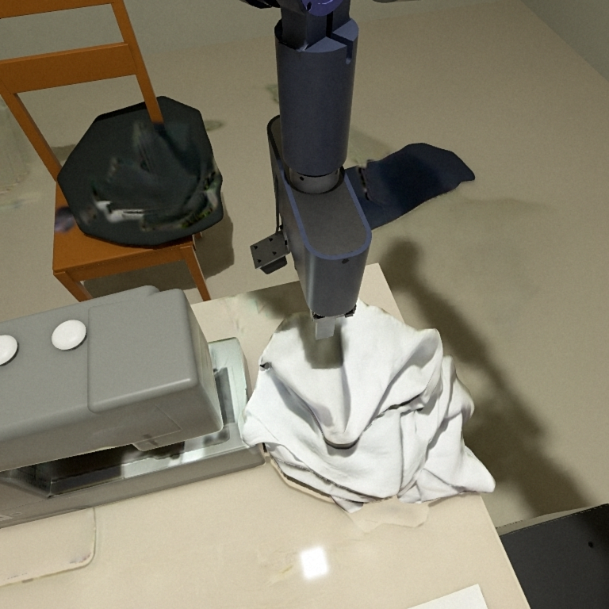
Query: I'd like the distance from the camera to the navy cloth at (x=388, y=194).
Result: 1897mm.
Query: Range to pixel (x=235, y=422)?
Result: 543mm.
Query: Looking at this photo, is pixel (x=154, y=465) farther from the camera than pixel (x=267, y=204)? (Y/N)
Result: N.
